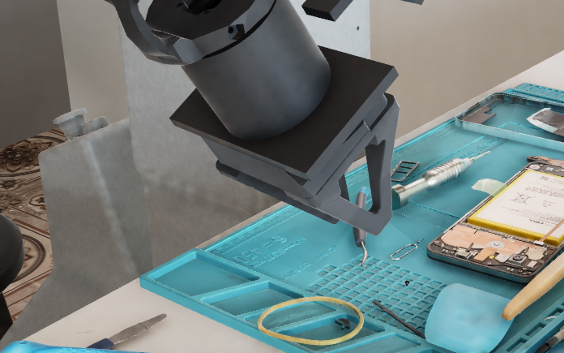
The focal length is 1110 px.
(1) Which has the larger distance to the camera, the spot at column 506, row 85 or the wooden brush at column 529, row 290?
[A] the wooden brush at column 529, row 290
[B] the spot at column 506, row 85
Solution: B
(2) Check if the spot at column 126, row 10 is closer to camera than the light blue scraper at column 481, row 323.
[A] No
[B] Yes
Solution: B
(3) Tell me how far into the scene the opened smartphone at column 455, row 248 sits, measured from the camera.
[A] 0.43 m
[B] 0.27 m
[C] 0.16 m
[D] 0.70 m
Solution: D
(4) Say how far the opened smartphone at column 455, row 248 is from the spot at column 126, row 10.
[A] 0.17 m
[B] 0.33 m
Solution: B
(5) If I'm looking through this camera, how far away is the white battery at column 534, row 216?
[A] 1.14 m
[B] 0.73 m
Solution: B
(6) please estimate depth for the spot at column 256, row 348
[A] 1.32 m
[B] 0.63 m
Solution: B
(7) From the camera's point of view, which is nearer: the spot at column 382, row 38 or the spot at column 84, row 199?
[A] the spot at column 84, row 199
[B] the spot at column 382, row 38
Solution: A
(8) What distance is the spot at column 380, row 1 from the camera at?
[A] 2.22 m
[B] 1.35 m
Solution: A
